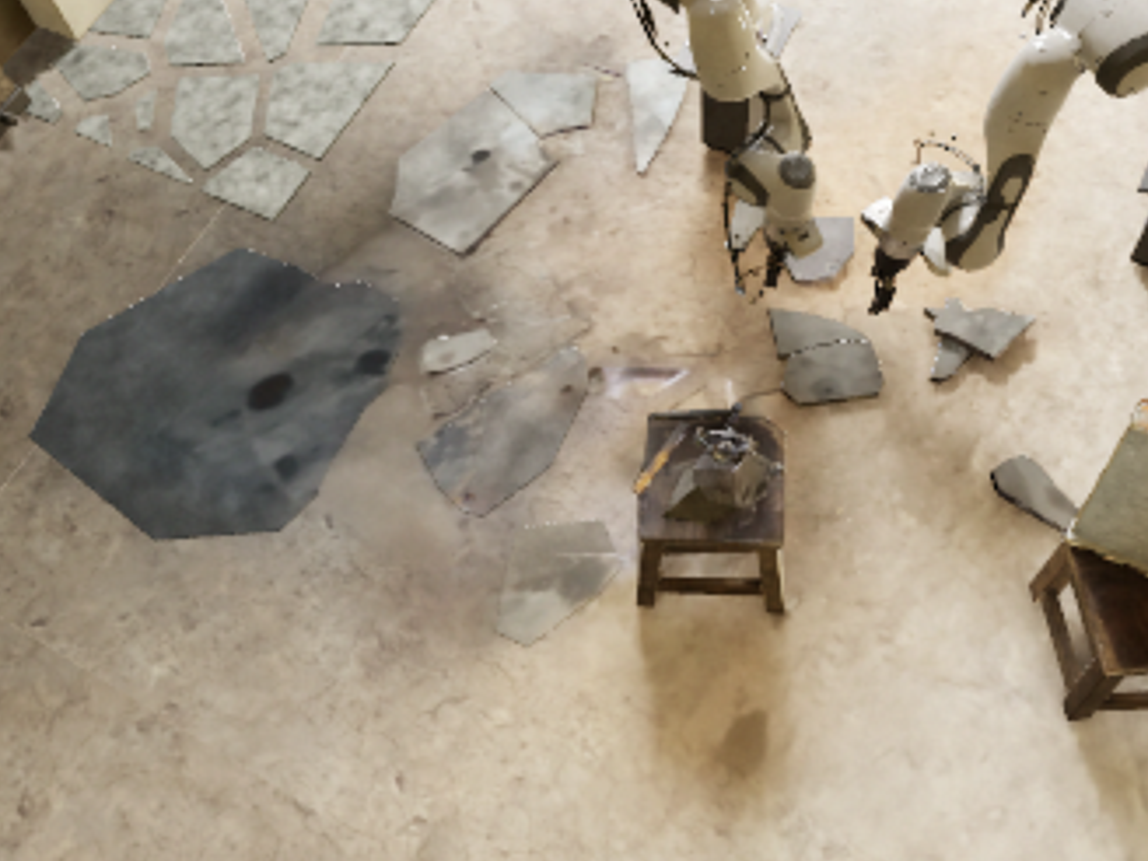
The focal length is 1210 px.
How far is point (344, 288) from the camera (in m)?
2.805
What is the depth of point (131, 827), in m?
2.377
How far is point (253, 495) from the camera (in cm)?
262.7
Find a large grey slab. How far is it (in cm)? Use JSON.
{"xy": [488, 180], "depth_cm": 285.2}
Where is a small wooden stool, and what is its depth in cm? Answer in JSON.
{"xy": [1125, 638], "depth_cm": 195.4}
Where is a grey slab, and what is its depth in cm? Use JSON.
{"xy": [572, 99], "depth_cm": 290.9}
